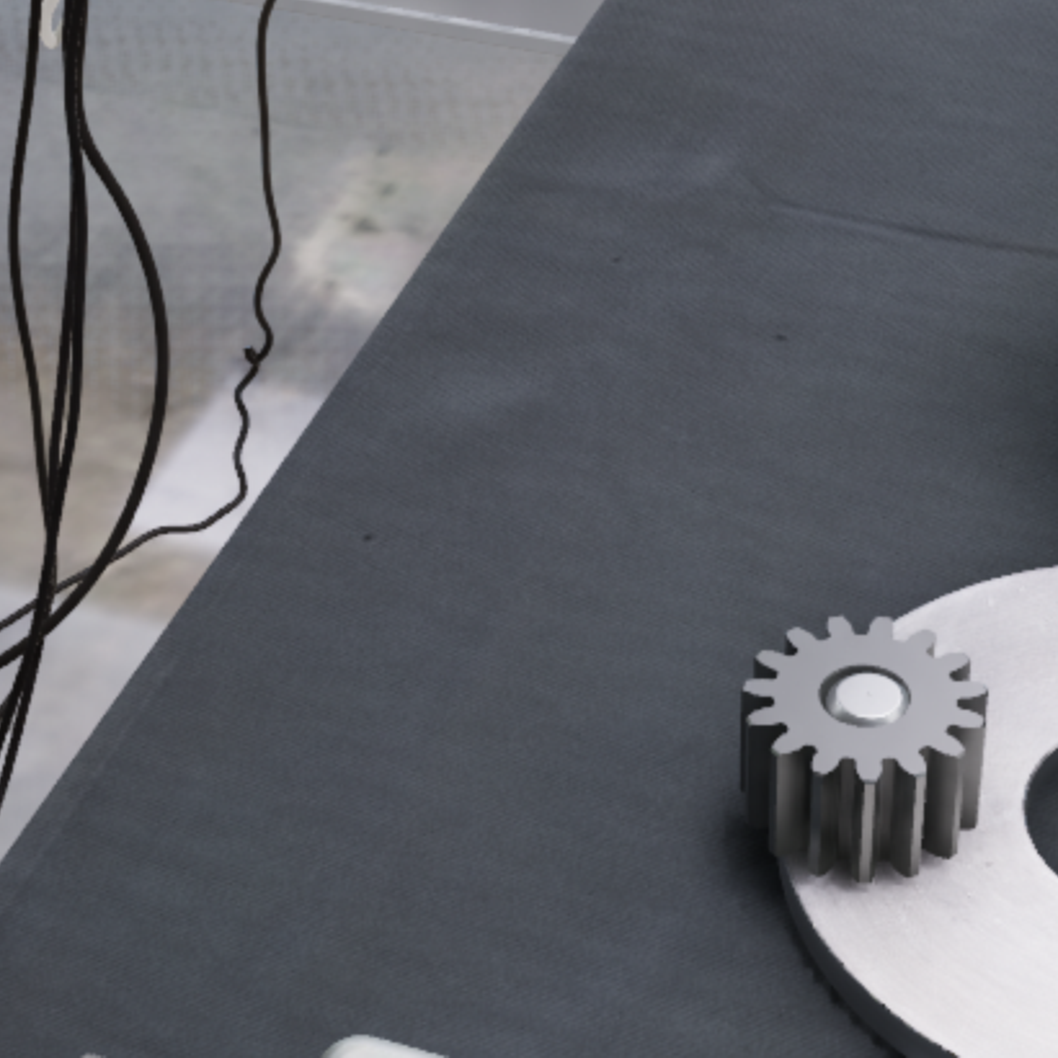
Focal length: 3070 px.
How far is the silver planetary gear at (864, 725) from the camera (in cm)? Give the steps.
Physical size ≈ 4.4 cm
Edge pixels: (864, 634), (864, 881)
Apparent size = 881 − 634 = 247 px
Distance = focal length × physical size ÷ apparent size = 3070 × 4.4 ÷ 247 = 54.7 cm
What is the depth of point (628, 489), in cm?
62.9
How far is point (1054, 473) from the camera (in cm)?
62.5
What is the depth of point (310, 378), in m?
2.15
